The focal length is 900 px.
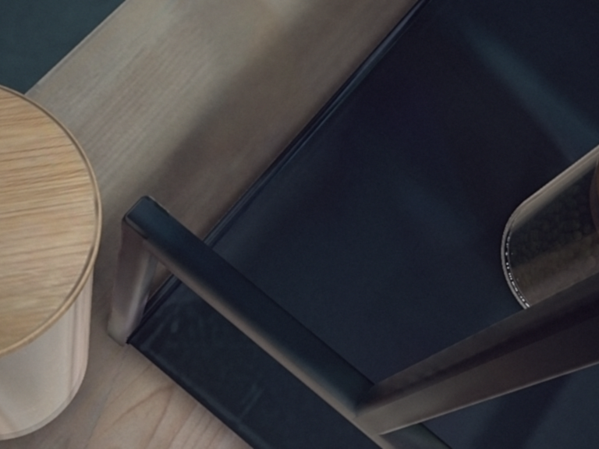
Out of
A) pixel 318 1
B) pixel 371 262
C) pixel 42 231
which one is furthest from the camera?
pixel 318 1

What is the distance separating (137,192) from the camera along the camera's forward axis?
37.3 cm

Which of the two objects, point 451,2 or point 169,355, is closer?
point 169,355

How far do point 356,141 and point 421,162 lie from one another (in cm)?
3.0

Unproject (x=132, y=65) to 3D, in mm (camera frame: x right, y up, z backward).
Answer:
(-73, 69, -392)

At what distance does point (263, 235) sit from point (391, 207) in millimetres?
58

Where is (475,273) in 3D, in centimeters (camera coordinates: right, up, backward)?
(7.4, -2.1, -38.3)

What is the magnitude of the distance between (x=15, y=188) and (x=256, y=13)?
9.32 inches

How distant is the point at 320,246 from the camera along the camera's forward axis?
14.59 inches

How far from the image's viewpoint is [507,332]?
0.147m

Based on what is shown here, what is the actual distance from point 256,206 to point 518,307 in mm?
118

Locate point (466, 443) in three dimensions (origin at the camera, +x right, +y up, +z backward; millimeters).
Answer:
(65, -86, -358)

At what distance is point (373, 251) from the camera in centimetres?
37.6

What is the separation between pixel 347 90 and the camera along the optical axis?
15.46 inches

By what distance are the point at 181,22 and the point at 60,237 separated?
22.6cm

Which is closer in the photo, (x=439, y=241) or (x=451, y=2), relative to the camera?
(x=439, y=241)

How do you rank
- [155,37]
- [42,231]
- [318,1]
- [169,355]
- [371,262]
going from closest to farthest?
[42,231]
[169,355]
[371,262]
[155,37]
[318,1]

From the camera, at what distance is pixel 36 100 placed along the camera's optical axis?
37.6 cm

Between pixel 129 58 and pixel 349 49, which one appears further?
pixel 349 49

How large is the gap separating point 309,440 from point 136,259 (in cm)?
13.4

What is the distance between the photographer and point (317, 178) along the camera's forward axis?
1.248 feet

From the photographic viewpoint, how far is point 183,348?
343mm

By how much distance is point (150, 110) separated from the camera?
0.387 meters
